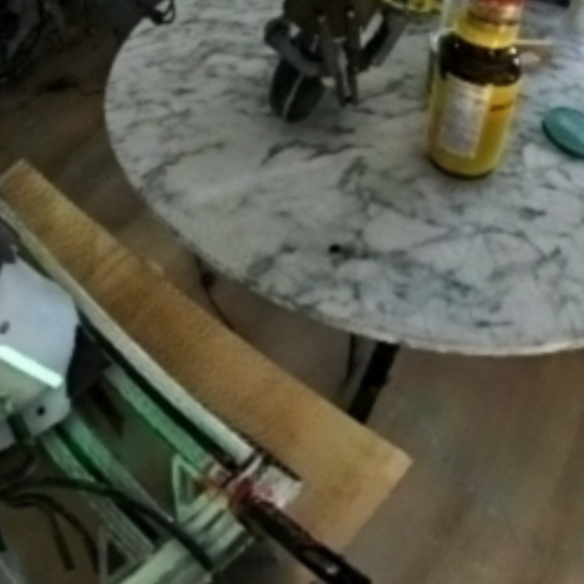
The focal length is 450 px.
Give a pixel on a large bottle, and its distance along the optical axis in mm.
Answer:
(473, 155), 381 mm

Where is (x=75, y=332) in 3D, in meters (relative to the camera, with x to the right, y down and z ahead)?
(-0.176, 0.040, 0.340)

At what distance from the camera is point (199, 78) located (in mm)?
542

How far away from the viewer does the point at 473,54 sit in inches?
12.13

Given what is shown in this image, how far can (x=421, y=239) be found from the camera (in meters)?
0.388

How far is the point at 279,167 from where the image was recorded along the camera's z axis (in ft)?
1.458

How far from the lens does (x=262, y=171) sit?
44.3 centimetres

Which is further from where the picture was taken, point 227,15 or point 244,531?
point 227,15

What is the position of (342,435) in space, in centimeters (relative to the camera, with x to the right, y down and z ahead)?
(4.1, 11.2, 33.7)

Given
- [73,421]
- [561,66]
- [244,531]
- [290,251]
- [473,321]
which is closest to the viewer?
[244,531]

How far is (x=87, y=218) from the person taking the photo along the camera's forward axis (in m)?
0.465

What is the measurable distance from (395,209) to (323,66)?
5.77 inches

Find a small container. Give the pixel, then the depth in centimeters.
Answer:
(491, 8), 26.2 centimeters

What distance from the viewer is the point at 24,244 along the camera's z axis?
0.402 m

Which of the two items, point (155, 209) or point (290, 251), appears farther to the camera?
point (155, 209)

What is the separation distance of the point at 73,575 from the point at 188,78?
23.17 inches

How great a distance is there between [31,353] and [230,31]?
0.568 m

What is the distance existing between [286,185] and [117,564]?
0.366 meters

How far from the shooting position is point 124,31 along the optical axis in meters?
1.153
